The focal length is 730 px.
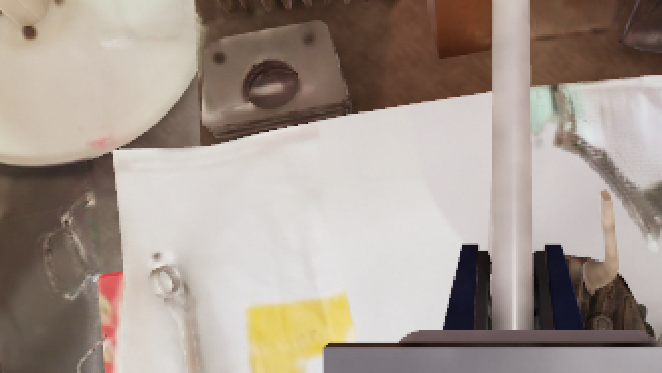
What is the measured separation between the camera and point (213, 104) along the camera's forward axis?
0.69 m

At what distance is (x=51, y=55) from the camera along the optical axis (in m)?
0.98

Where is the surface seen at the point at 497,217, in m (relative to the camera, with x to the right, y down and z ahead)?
(0.031, 0.006, 0.136)

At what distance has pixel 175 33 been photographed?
1.00m

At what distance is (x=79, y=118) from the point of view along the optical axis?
0.98m

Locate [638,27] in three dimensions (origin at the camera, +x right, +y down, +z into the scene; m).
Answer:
(0.285, -0.150, 0.648)

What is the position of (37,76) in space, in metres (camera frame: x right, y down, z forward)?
(-0.334, -0.128, 0.979)

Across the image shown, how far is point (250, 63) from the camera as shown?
699 mm

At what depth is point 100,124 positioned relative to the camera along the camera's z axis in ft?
3.21

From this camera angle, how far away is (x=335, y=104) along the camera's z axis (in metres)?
0.68

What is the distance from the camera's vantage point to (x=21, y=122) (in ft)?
3.24

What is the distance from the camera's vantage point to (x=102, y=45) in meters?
0.98

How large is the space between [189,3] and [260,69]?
34.3cm
